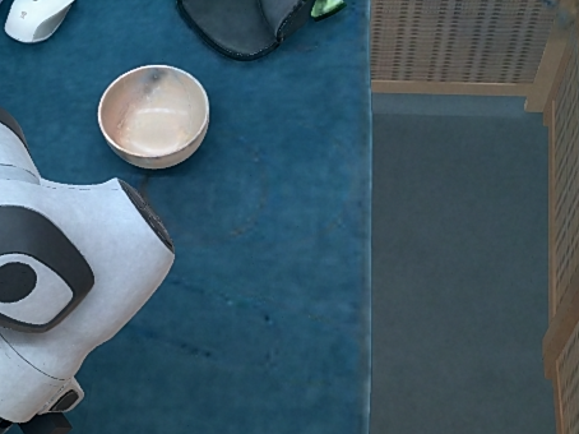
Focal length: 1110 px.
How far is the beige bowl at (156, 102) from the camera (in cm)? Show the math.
Physical size ≈ 11.9 cm
Opposite edges: (98, 116), (209, 116)
Apparent size = 209 - 98 = 111 px
Depth = focal length × physical size / apparent size = 1110 × 11.9 / 111 = 119.0 cm
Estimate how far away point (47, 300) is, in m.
0.735
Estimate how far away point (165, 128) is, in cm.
122.1
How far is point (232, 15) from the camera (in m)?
1.304
